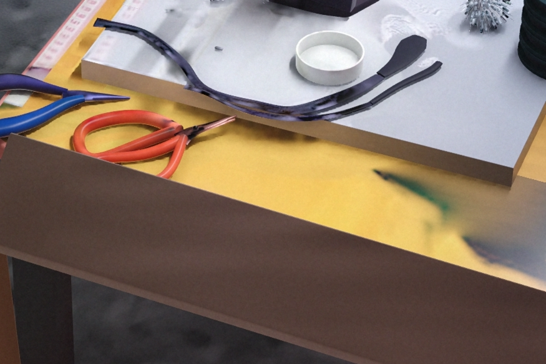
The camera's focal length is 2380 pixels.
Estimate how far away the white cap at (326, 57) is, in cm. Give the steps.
True size ≈ 5.1 cm
Opposite edges: (295, 57), (364, 57)
Size in pixels = 364 - 295 = 69 px
Depth = focal length * true size / size in pixels = 2380 * 5.1 / 69 = 175.9 cm
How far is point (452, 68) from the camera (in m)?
1.786
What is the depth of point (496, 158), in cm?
170.2
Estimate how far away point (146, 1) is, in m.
1.846
